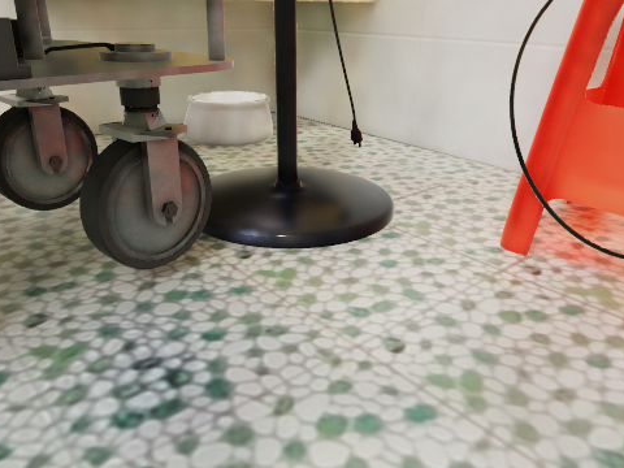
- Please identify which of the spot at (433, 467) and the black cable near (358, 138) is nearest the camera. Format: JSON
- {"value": "spot at (433, 467)"}
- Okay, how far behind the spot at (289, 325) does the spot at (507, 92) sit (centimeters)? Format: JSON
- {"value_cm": 59.0}
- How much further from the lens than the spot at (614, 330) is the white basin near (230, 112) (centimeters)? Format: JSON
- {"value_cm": 76.1}
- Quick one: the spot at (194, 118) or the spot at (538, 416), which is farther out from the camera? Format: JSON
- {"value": "spot at (194, 118)"}
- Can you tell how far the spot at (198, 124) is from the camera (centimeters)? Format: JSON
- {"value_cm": 141.6}
